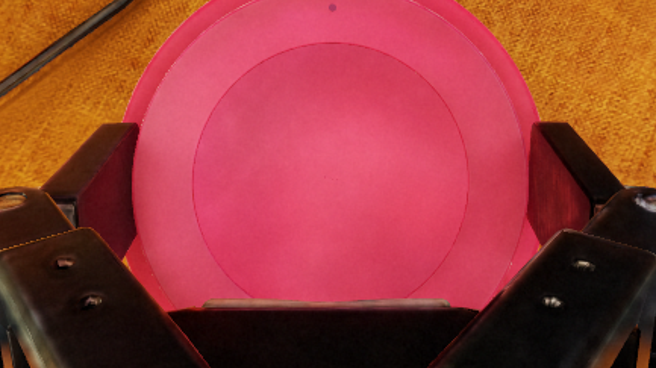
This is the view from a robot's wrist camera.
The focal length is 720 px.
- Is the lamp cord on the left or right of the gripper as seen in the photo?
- left
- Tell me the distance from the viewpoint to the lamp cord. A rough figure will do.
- roughly 28 cm
